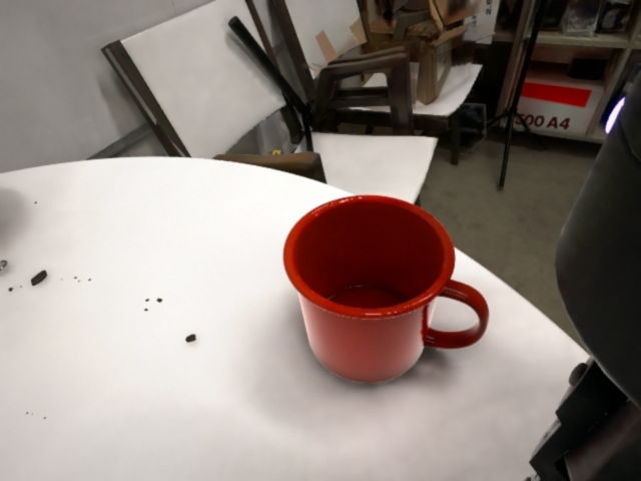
Prompt: In terms of distance to the camera, which is greater: the red mug at pixel 340,281 or the light stand at pixel 537,20? Answer in a sentence.
Response: When the red mug at pixel 340,281 and the light stand at pixel 537,20 are compared by camera distance, the farther is the light stand.

Prompt: In terms of distance to the camera, which is greater: the surface at 61,142 or the surface at 564,79? Answer in a sentence.
Response: When the surface at 61,142 and the surface at 564,79 are compared by camera distance, the farther is the surface at 564,79.

Prompt: In terms of distance to the camera, which is greater: the surface at 242,324 or the surface at 432,465? Answer in a sentence.
Response: When the surface at 242,324 and the surface at 432,465 are compared by camera distance, the farther is the surface at 242,324.

Prompt: In terms of distance to the camera, which is greater: the surface at 495,236 or the surface at 580,361? Answer in a sentence.
Response: When the surface at 495,236 and the surface at 580,361 are compared by camera distance, the farther is the surface at 495,236.

Prompt: Depth to the surface at 172,463, please. Answer in a sentence.
Response: The range from the camera to the surface at 172,463 is 20.9 cm.

